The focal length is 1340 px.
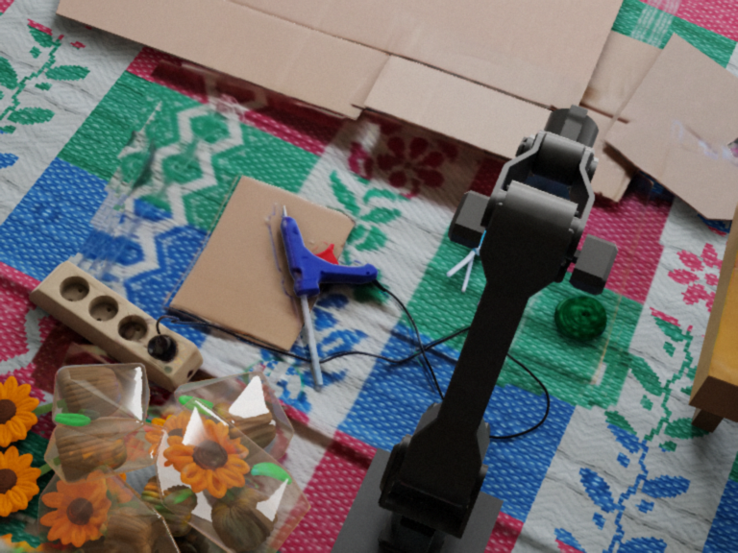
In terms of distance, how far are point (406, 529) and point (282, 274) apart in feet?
1.69

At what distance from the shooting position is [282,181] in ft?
5.84

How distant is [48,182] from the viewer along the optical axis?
1.74m

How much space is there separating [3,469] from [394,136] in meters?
0.69

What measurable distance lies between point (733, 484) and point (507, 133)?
0.55 meters

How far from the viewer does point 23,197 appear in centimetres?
172.4

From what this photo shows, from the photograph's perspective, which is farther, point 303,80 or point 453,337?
point 303,80

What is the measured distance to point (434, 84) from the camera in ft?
6.10

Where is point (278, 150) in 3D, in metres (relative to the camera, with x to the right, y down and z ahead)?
(-0.123, -0.171, 1.809)

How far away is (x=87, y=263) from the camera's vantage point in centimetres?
168.1

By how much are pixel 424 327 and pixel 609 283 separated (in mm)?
260

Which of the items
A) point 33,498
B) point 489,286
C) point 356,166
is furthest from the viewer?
point 356,166

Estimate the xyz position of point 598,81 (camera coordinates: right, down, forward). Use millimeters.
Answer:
(330, -282, 1928)

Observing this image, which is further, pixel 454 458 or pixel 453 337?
pixel 453 337

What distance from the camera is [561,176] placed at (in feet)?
3.85

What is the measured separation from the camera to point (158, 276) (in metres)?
1.68

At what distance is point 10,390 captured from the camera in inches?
61.59
